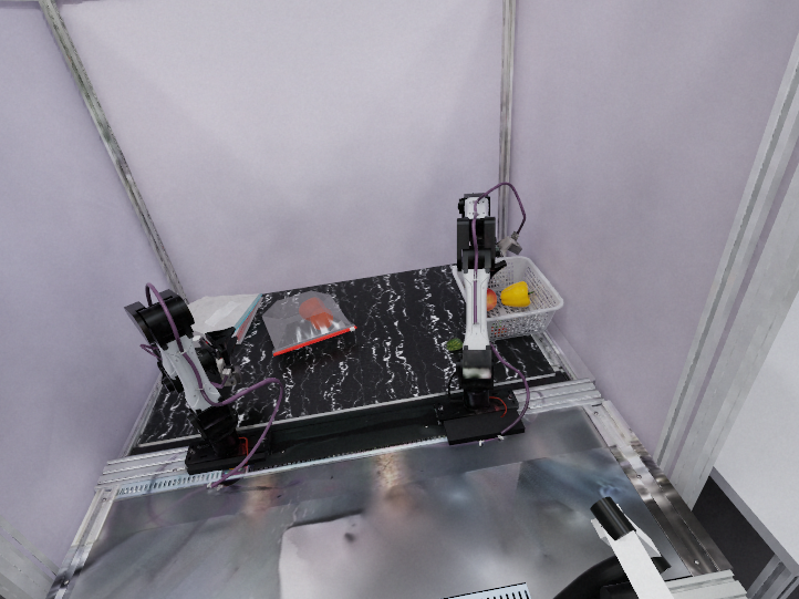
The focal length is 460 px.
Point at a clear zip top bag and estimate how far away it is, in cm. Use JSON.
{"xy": [305, 330], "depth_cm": 142.2}
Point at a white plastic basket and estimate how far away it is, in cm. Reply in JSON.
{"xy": [517, 264], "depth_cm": 156.3}
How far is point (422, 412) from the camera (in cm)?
116.6
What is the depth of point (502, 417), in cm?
110.2
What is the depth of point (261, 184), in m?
1.53
